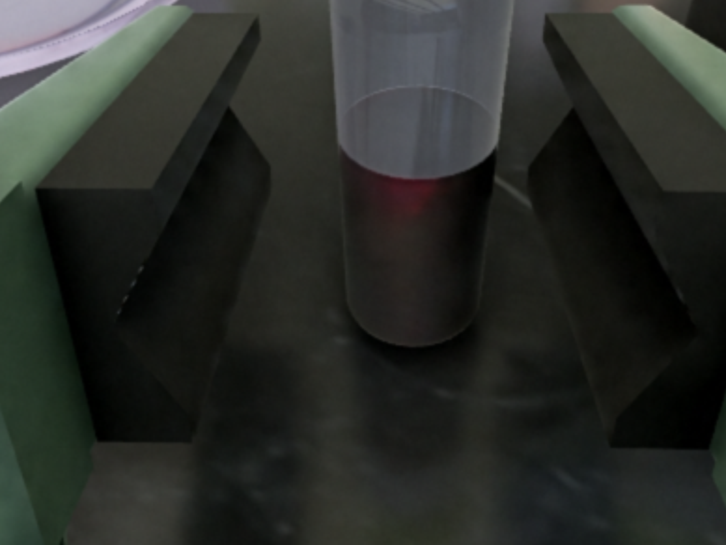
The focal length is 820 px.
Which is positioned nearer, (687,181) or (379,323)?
(687,181)

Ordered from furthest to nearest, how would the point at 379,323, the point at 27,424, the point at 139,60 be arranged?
the point at 379,323, the point at 139,60, the point at 27,424

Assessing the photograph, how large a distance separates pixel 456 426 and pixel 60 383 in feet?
0.174

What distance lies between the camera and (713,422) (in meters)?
0.061

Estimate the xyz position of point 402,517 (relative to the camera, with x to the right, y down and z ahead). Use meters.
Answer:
(0.004, 0.027, 0.089)

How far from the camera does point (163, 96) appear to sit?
0.228ft

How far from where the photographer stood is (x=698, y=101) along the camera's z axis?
0.068 m

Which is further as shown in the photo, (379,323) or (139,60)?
(379,323)

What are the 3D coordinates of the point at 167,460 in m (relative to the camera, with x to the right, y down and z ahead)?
(-0.023, 0.022, 0.095)

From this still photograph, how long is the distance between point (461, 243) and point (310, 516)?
0.035m

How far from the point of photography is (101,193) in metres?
0.053

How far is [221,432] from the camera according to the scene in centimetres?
9.8

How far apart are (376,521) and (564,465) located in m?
0.023

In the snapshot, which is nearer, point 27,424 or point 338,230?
point 27,424

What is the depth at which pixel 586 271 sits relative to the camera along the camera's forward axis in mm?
76

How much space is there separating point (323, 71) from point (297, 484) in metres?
0.088

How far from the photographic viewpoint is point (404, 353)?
0.106m

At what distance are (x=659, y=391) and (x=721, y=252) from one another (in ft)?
0.038

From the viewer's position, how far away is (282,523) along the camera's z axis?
0.291 ft

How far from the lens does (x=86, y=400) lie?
6.1 cm

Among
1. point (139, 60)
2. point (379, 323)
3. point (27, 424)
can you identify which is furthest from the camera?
point (379, 323)

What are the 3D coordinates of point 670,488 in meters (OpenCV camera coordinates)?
(0.035, 0.024, 0.091)
